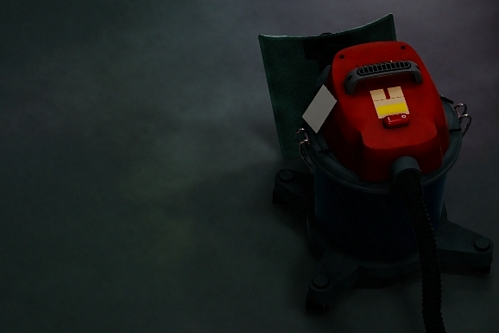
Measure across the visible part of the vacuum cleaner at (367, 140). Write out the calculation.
Actual span ≈ 45.1 cm
Edges: (351, 46), (392, 276)
Apparent span = √((392 − 351)² + (276 − 46)²) = 234 px
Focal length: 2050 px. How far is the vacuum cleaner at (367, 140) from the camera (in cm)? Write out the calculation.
Depth = focal length × actual span / apparent span = 2050 × 45.1 / 234 = 395.1 cm
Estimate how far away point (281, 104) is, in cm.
408.0
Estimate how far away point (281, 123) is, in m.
4.133
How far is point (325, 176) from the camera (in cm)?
382.3
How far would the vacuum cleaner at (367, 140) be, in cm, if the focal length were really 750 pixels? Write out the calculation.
Depth = focal length × actual span / apparent span = 750 × 45.1 / 234 = 144.6 cm
